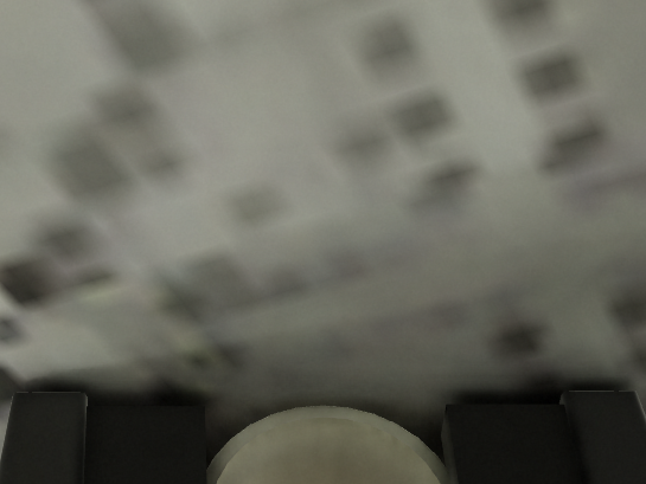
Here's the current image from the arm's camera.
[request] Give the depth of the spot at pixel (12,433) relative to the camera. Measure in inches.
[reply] 4.2
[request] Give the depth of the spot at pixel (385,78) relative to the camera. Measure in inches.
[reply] 3.5
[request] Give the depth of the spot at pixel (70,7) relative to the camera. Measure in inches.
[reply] 3.3
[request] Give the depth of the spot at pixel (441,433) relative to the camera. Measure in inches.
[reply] 4.5
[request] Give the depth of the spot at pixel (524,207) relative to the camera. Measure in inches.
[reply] 3.9
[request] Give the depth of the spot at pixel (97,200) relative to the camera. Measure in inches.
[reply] 3.8
